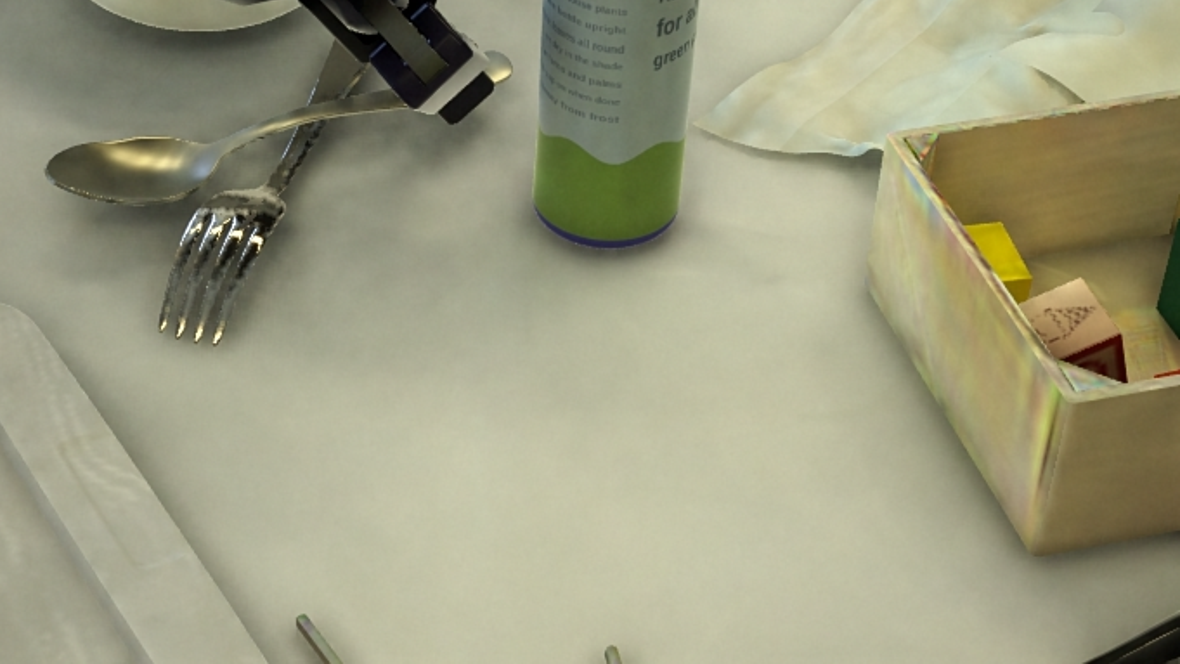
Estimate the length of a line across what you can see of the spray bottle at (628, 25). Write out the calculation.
Real span ~ 5.0 cm
Edge pixels: (542, 20), (696, 30)
Apparent span = sqrt((696 - 542)**2 + (30 - 20)**2) = 154 px
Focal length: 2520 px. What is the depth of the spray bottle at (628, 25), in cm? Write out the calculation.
Depth = focal length * real span / apparent span = 2520 * 5.0 / 154 = 81.8 cm
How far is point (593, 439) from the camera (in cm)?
78.0
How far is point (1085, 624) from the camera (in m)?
0.73
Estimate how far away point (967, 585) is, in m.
0.74
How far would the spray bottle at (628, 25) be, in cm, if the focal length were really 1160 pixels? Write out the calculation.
Depth = focal length * real span / apparent span = 1160 * 5.0 / 154 = 37.7 cm
